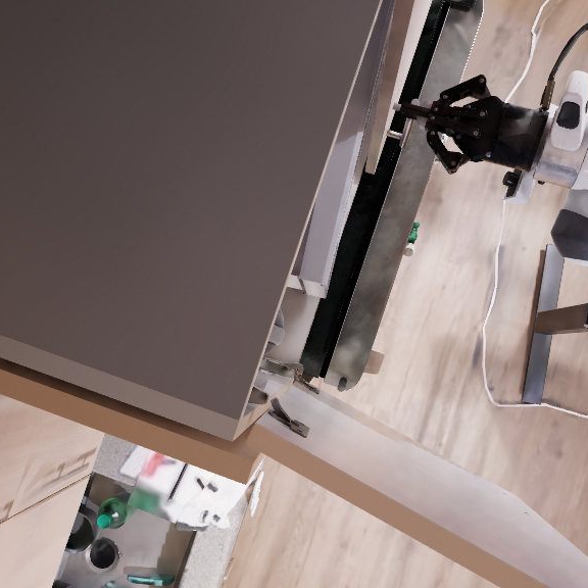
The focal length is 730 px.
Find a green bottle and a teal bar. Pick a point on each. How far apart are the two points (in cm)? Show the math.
Green bottle: at (109, 516), depth ≈ 213.4 cm
Teal bar: at (157, 581), depth ≈ 224.1 cm
Difference in the image plane ≈ 26.5 cm
Depth difference = 224.1 - 213.4 = 10.7 cm
Straight-line distance = sqrt(difference in the image plane^2 + depth difference^2) = sqrt(26.5^2 + 10.7^2) = 28.6 cm
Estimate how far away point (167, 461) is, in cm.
215.1
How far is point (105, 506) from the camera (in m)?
2.179
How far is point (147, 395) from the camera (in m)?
0.570
